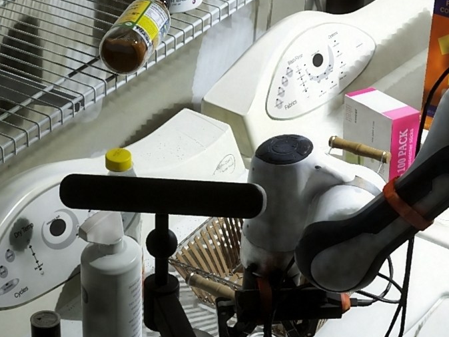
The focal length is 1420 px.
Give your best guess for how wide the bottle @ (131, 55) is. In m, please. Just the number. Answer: 0.07
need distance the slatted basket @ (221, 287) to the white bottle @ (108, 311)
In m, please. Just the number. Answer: 0.16
